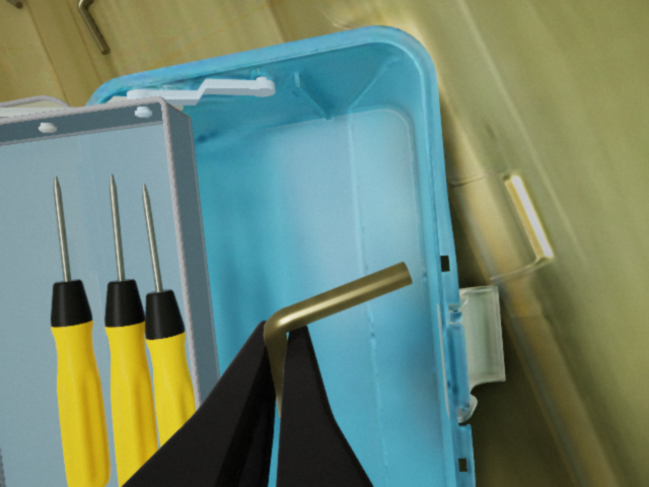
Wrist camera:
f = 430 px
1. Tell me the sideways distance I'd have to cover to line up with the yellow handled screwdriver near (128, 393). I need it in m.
It's 0.072 m left.
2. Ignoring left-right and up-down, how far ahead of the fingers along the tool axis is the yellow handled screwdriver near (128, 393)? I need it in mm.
Still 39 mm.
